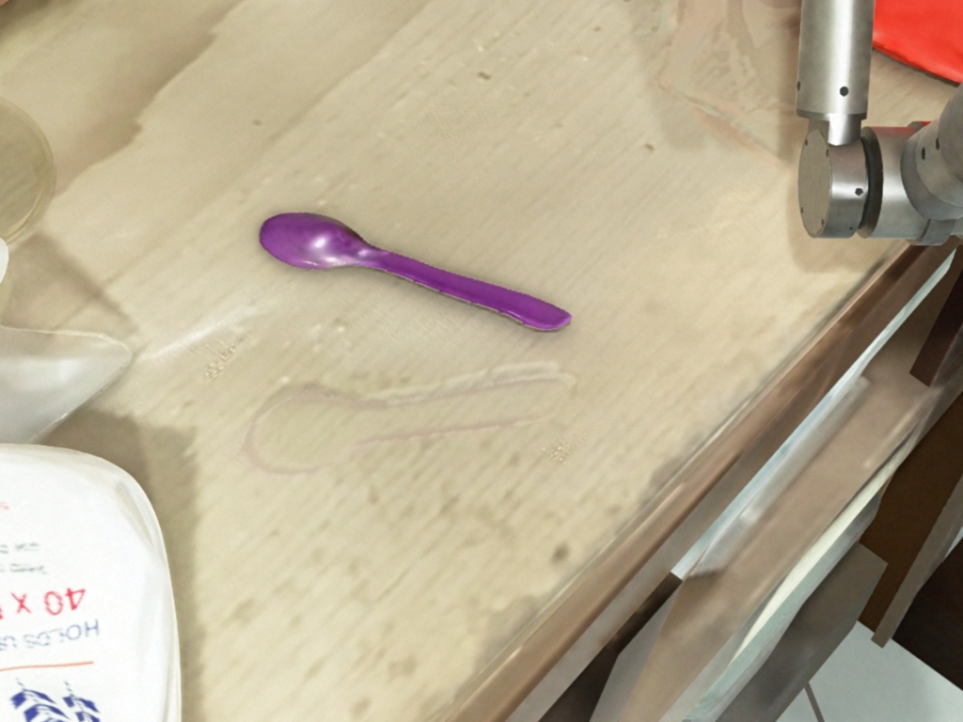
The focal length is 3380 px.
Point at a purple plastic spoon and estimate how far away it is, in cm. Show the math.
Pixel: (283, 238)
Edge pixels: (260, 228), (544, 301)
Apparent size = √((544 - 260)² + (301 - 228)²) = 293 px
Real size ≈ 16.3 cm
Depth = focal length · real size / apparent size = 3380 · 16.3 / 293 = 188.0 cm
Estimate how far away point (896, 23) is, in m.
2.028
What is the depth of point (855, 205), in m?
1.762
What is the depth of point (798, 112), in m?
1.772
